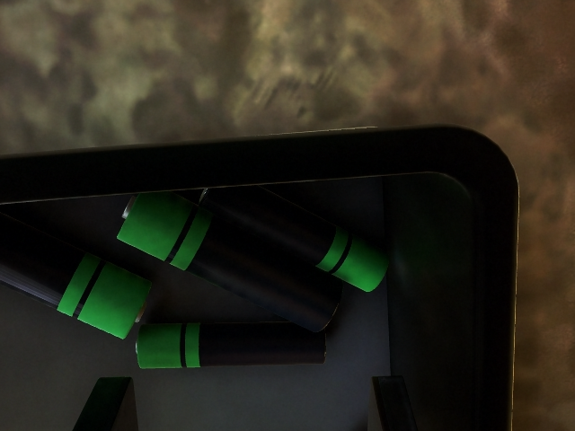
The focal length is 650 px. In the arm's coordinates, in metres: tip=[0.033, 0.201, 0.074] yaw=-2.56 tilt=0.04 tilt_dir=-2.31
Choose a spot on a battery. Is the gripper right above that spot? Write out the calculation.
Battery: pixel (280, 345)
Spot straight below the gripper: (253, 357)
Gap right in the picture ~ 0.007 m
Gap up in the picture ~ 0.009 m
Picture right, in the arm's axes = (cos(yaw), sin(yaw)) = (cos(-2.56), sin(-2.56)) = (-0.836, -0.549)
Picture up, in the arm's axes = (-sin(yaw), cos(yaw)) = (0.549, -0.836)
Move = gap right * picture right + gap up * picture up = 0.007 * (-0.836, -0.549) + 0.009 * (0.549, -0.836) = (-0.001, -0.011) m
Target = tip + move = (0.033, 0.201) + (-0.001, -0.011) = (0.032, 0.190) m
Length of the move = sqrt((-0.001)**2 + (-0.011)**2) = 0.011 m
Lined up (within 0.02 m)? 0.011 < 0.02, so yes
